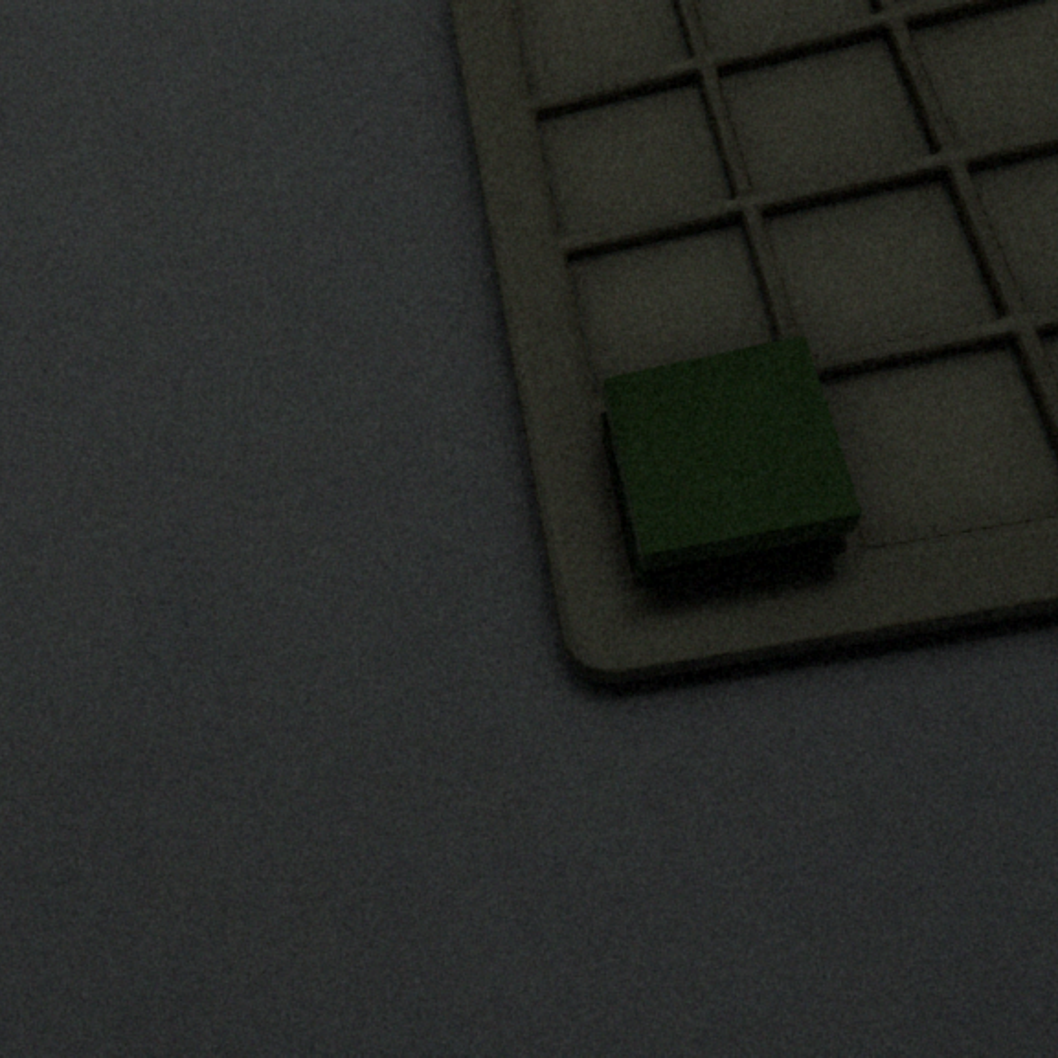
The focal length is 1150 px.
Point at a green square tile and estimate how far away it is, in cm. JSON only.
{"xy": [728, 452], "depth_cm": 13.8}
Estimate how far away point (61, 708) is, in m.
0.167
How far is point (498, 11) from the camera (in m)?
0.194
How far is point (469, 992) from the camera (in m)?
0.139
